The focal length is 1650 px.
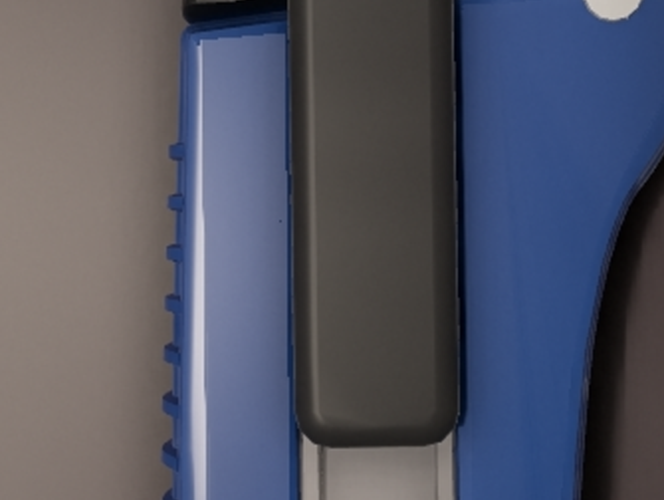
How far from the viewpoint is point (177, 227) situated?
0.385 ft

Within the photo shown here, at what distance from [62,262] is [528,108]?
1.55 inches

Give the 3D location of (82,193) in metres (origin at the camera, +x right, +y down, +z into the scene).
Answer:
(-0.019, -0.004, 0.128)

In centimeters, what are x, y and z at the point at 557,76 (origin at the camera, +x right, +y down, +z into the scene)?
(1.5, -1.2, 11.2)

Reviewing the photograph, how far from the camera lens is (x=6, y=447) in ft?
0.423

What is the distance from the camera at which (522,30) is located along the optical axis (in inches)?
4.41

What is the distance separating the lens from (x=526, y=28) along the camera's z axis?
11.2 centimetres

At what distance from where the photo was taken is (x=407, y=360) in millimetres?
110

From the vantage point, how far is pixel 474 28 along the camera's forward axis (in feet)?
0.367

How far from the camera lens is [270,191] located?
0.370 ft

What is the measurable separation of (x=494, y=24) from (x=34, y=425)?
48 mm

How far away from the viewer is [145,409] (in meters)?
0.129

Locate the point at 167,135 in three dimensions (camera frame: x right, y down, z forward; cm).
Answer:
(-1.3, -0.9, 12.8)

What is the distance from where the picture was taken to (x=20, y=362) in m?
0.129
